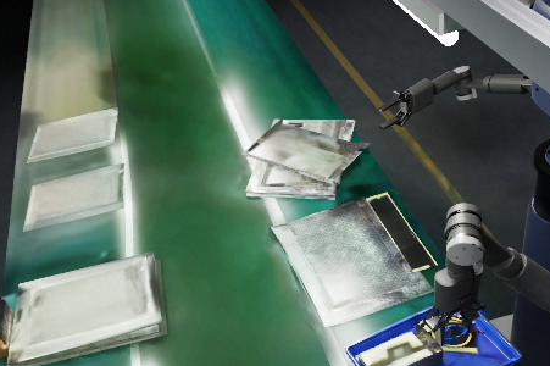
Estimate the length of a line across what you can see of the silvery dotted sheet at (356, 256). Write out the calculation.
True size ≈ 28.2 cm
Edge pixels: (304, 285), (391, 238)
Size in pixels = √((391 − 304)² + (285 − 238)²) = 99 px
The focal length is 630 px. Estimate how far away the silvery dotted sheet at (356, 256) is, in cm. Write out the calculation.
Depth = focal length × true size / size in pixels = 630 × 28.2 / 99 = 179.5 cm
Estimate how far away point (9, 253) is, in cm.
211.4
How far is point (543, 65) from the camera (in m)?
0.66
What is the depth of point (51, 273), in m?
1.98
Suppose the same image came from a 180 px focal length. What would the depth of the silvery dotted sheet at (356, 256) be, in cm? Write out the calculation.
Depth = focal length × true size / size in pixels = 180 × 28.2 / 99 = 51.3 cm
